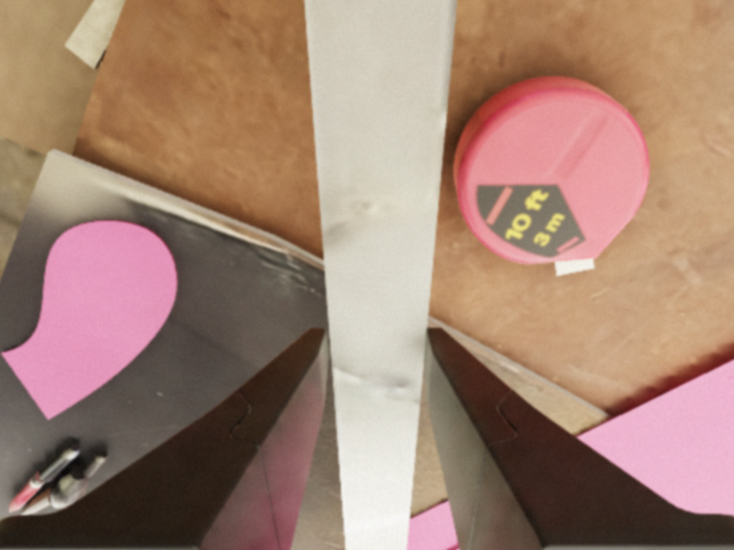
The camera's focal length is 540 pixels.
> How far is the pink scrap at (120,300) from the pink tape measure at (531,205)? Report lengths in cm.
15.0 cm.
> How far is the silver metal ruler at (392,206) from point (457,260)? Report lengths in cm.
9.0 cm.
> How far is point (703,51) from point (576,471)? Report lengths in cm.
13.9 cm.
